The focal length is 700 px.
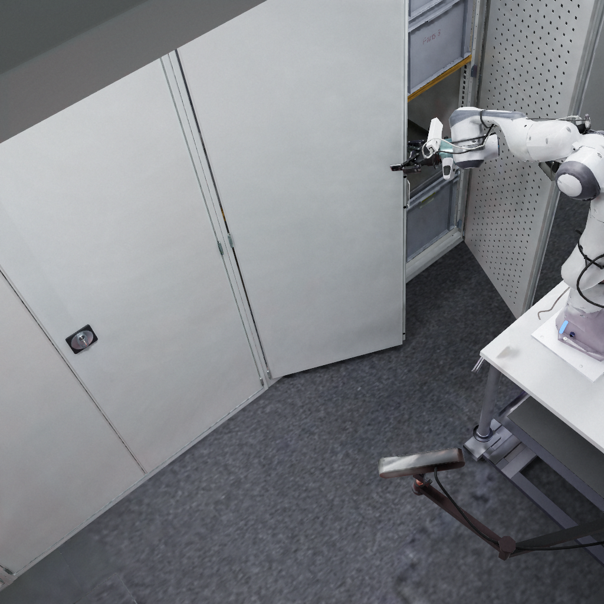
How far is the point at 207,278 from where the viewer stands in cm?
247.0

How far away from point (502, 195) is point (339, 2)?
1375 mm

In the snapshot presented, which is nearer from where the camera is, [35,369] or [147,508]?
[35,369]

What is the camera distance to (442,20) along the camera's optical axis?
253.9 centimetres

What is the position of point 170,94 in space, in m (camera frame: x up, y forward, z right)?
(0.565, 1.909, -0.358)

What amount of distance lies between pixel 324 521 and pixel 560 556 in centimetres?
90.1

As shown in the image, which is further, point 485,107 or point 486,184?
point 486,184

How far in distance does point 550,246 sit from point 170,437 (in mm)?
2075

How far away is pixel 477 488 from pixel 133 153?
1872 millimetres

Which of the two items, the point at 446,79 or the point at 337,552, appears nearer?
the point at 337,552

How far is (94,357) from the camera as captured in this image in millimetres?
2335

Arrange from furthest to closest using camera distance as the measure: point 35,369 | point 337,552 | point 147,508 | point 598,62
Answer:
point 598,62 → point 147,508 → point 337,552 → point 35,369

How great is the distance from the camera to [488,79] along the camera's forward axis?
2730 millimetres

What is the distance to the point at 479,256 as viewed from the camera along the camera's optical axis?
341.9cm

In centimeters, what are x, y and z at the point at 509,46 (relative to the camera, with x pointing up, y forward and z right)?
(90.7, 249.0, 73.9)

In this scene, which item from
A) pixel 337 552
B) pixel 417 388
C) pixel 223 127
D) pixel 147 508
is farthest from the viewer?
pixel 417 388

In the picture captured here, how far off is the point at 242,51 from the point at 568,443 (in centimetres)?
176.2

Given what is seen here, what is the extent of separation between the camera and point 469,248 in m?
3.57

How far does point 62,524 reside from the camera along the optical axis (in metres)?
2.79

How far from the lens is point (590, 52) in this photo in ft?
6.76

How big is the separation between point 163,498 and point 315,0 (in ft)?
6.76

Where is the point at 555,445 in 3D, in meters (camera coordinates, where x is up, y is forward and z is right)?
(-0.520, 2.537, 0.920)

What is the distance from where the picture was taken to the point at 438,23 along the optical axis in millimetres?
2534
